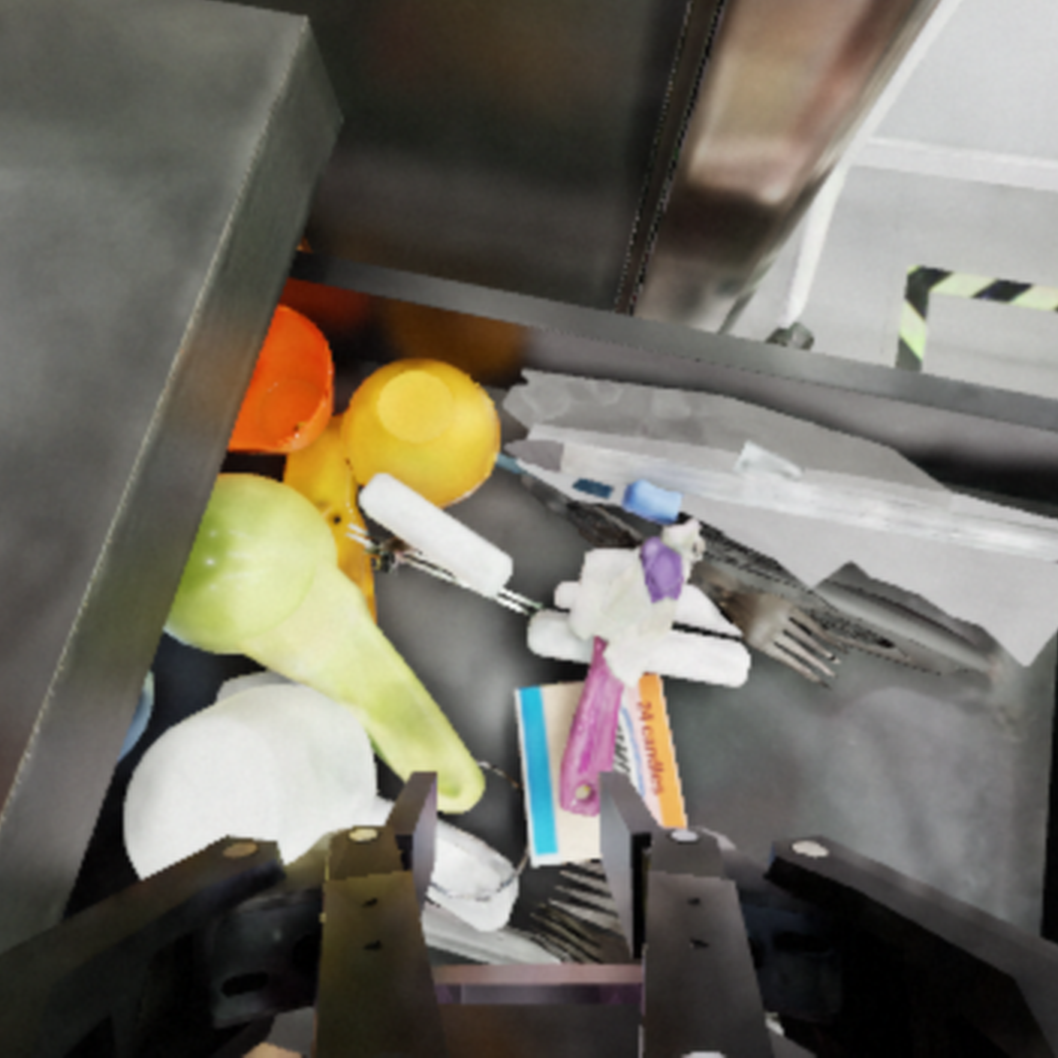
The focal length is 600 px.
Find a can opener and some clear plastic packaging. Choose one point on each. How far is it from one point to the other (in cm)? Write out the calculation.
Can opener: pixel (447, 538), depth ≈ 24.8 cm
Clear plastic packaging: pixel (947, 525), depth ≈ 24.1 cm
Difference across the image ≈ 20.3 cm
Depth difference = 24.8 − 24.1 = 0.7 cm
Distance = √(difference across the image² + depth difference²) = √(20.3² + 0.7²) = 20.3 cm
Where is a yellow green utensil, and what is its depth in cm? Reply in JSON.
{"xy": [305, 631], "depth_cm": 25.3}
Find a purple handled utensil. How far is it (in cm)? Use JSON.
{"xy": [637, 613], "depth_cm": 23.7}
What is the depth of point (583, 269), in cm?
28.3
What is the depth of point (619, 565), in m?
0.235
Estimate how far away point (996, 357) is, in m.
1.051
